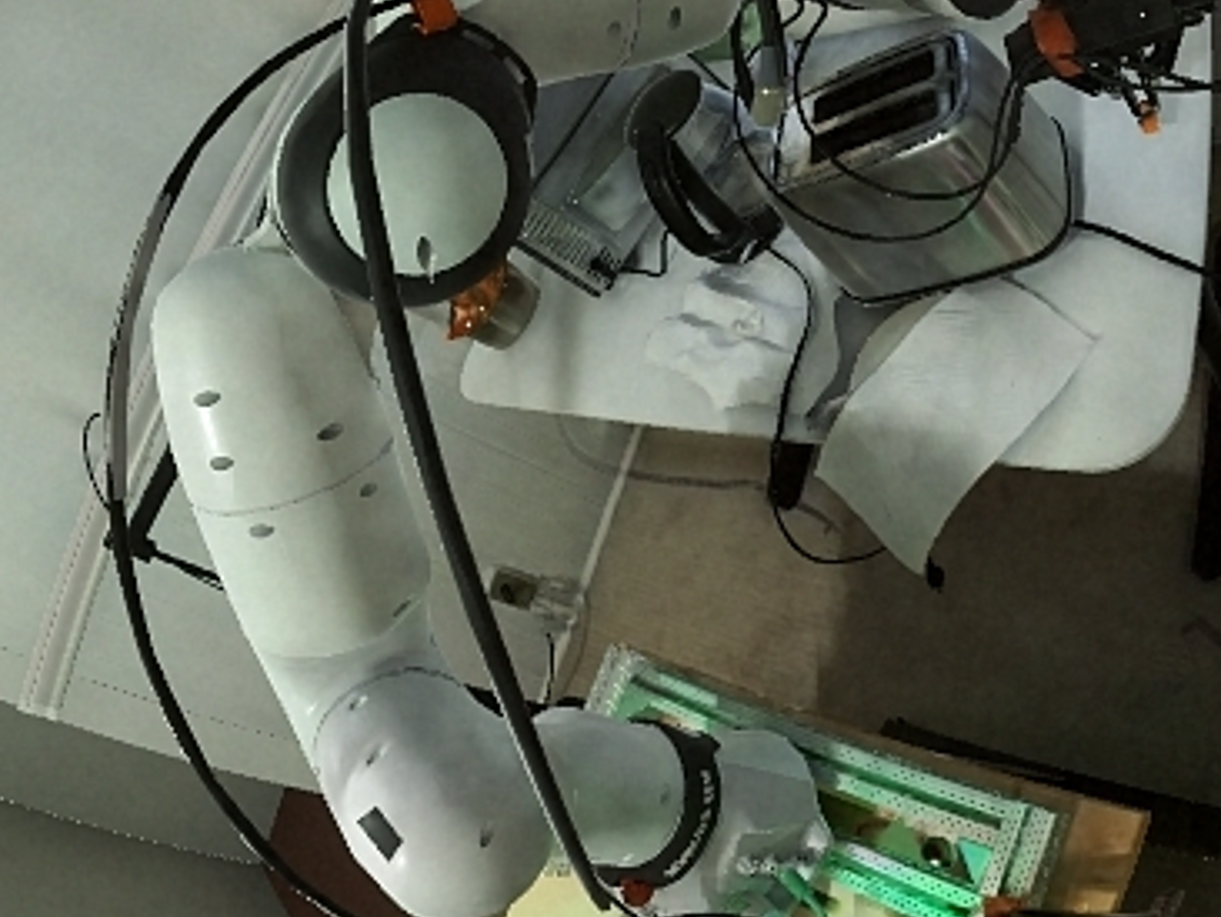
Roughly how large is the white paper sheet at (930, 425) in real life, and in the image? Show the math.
Real size ≈ 26.1 cm
Edge pixels: (861, 519), (1029, 293)
Size in pixels = √((1029 - 861)² + (519 - 293)²) = 282 px
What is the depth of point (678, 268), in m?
1.144
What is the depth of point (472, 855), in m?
0.349
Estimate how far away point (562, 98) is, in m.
1.166
